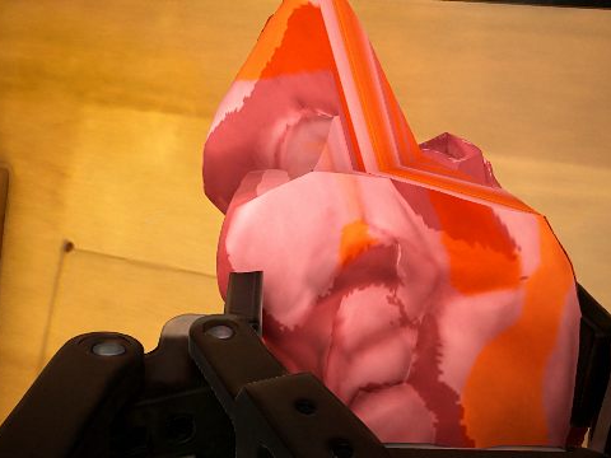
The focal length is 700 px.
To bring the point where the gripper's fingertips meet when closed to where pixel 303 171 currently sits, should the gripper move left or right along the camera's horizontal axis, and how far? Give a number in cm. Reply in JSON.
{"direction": "left", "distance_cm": 2.1}

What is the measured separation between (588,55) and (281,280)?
0.21 meters

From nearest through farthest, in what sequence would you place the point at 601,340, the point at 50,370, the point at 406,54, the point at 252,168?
the point at 50,370 < the point at 601,340 < the point at 252,168 < the point at 406,54

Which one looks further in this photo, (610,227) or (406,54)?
(406,54)

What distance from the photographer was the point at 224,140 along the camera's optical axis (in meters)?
0.18

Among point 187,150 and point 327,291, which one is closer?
point 327,291

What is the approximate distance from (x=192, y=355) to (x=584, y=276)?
8.56 inches

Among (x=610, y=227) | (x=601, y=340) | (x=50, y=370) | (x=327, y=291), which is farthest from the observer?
(x=610, y=227)

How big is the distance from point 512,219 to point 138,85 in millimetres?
259

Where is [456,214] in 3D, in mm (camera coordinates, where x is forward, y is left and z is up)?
(147, -31, 3)

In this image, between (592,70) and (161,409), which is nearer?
(161,409)

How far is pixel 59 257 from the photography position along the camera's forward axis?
35.3 cm

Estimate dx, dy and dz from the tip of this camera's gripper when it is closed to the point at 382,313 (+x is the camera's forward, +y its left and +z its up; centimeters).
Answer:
(-3.3, 0.5, -0.3)

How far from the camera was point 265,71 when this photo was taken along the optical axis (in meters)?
0.17

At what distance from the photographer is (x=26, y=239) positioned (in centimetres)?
35.9

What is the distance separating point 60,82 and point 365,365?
0.947ft

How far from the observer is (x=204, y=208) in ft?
1.10

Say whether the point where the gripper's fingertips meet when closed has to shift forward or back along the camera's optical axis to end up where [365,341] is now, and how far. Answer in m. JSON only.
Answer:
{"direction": "back", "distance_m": 0.034}

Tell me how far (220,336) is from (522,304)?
0.06 meters

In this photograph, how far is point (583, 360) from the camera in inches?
5.38

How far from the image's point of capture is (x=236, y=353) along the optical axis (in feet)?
0.38

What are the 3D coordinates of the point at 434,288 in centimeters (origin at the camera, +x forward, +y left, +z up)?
(14.1, -2.6, -1.2)

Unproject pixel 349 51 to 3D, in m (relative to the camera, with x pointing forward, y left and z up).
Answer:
(0.169, -0.011, 0.043)

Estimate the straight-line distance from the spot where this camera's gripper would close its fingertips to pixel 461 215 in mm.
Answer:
35

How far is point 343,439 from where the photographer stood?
0.300 feet

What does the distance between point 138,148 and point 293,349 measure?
22.0cm

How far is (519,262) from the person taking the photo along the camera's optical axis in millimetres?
137
